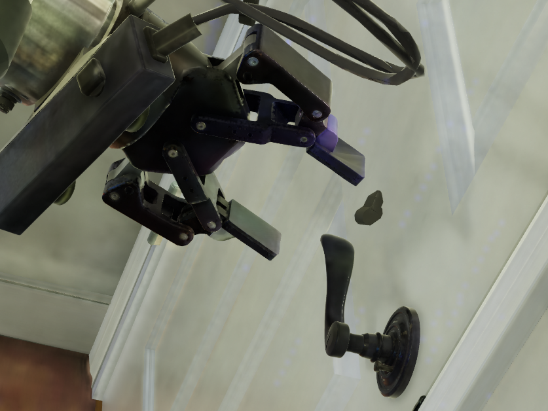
<question>Is the spot at x=16, y=252 or the spot at x=537, y=67 the nearer one?
(A) the spot at x=16, y=252 (B) the spot at x=537, y=67</question>
<answer>B</answer>
<question>Determine the distance from the spot at x=234, y=190 to the spot at x=90, y=370.
(A) 0.12 metres (B) 0.36 metres (C) 0.21 metres (D) 0.62 metres</question>
<answer>D</answer>
<question>At what distance from the camera does the spot at x=90, y=370 appear?
(A) 1.51 metres (B) 2.35 metres</question>
<answer>B</answer>
